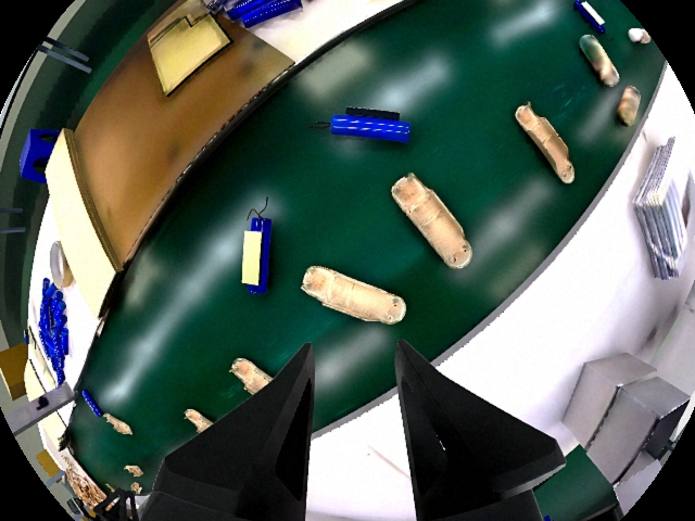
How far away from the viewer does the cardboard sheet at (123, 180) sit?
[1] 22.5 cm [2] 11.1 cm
[1]
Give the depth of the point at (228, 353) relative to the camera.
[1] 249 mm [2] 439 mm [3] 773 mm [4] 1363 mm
[1]
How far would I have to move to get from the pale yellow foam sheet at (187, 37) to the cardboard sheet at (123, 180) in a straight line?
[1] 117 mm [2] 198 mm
[2]
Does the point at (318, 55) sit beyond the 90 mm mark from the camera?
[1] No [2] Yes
[2]
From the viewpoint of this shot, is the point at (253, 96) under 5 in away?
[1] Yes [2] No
[2]
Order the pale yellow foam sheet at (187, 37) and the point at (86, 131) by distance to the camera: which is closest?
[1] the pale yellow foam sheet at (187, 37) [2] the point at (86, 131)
[1]
